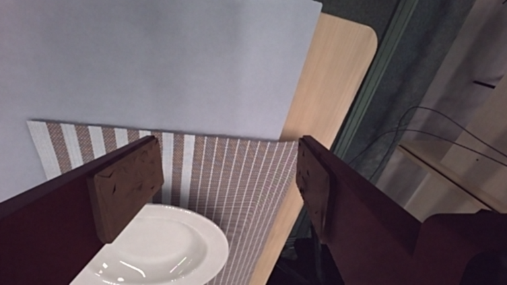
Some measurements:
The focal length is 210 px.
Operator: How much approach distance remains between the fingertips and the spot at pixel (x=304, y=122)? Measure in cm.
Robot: Estimated 19.0cm.
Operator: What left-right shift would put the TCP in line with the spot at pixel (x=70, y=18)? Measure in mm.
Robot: My estimate is 133mm to the left.
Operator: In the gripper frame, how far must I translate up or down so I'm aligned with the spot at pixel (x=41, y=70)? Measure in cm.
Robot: You'd move 4.3cm up.
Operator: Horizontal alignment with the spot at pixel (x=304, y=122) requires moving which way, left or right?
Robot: right
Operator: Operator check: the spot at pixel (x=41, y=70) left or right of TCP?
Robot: Left.
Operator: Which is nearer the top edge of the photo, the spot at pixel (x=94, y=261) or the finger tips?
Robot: The finger tips are closer to the top edge than the spot at pixel (x=94, y=261).
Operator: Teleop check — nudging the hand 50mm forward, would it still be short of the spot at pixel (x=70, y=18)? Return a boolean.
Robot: True
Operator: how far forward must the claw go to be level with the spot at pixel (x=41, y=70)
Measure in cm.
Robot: 9.9cm more.
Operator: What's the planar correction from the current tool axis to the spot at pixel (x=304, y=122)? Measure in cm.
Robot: It's 8.0cm to the right and 2.0cm down.
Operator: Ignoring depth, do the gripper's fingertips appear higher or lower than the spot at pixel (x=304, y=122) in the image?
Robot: The gripper's fingertips are lower in the image.
